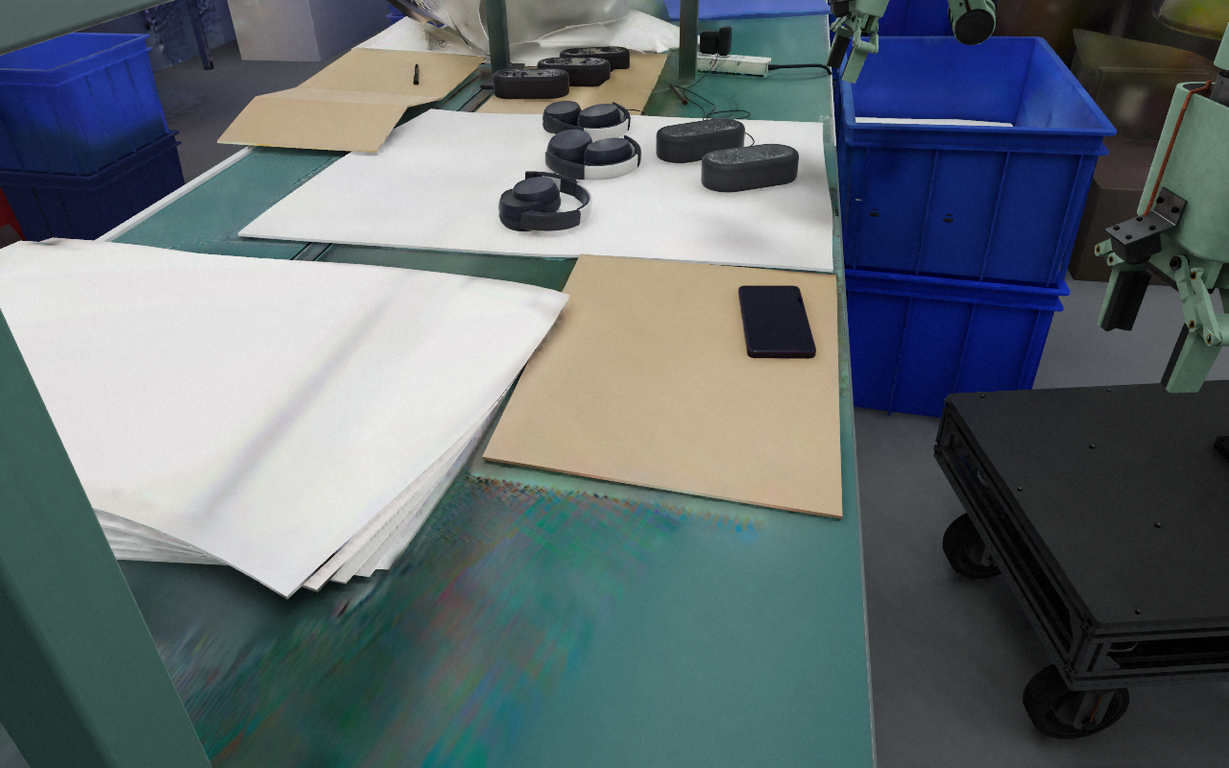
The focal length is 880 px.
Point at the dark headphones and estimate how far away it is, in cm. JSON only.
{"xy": [609, 163], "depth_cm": 151.7}
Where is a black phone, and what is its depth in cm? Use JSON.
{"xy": [769, 329], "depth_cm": 105.4}
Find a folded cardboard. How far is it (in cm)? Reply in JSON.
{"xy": [304, 114], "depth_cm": 175.4}
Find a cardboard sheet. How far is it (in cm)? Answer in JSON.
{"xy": [670, 372], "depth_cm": 99.6}
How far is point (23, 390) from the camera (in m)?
0.262
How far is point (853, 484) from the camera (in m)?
0.837
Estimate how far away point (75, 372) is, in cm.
94.6
